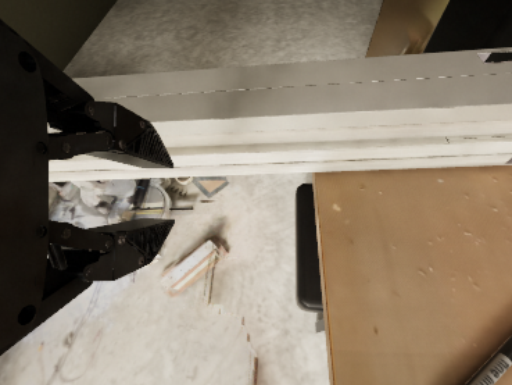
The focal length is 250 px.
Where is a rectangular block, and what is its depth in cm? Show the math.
Pixel: (188, 275)
Opposite edges: (165, 288), (216, 248)
Apparent span = √((216 - 165)² + (288 - 248)²) = 65 px
True span ≈ 28.5 cm
Distance from the camera = focal length × true span / apparent span = 250 × 28.5 / 65 = 109.6 cm
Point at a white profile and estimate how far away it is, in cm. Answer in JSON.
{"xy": [169, 173], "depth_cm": 31.8}
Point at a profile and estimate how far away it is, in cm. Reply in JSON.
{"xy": [407, 67], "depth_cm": 27.1}
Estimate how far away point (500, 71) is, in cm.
25.5
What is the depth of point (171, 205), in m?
1.434
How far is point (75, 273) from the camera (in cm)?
10.6
